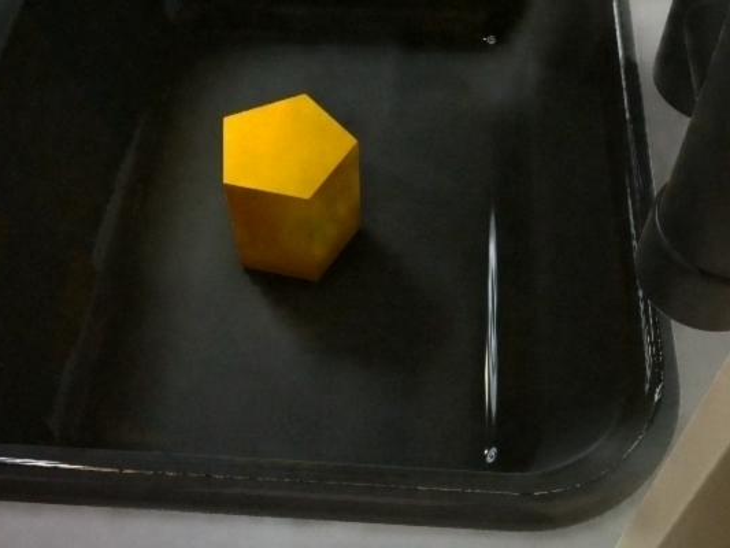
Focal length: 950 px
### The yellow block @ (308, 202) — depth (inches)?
About 10.0 in

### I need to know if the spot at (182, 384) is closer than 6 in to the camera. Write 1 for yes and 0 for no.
0

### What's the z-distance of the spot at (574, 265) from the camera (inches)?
About 9.5 in

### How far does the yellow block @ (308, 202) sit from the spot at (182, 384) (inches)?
About 2.5 in

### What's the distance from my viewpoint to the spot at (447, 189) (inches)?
About 12.1 in

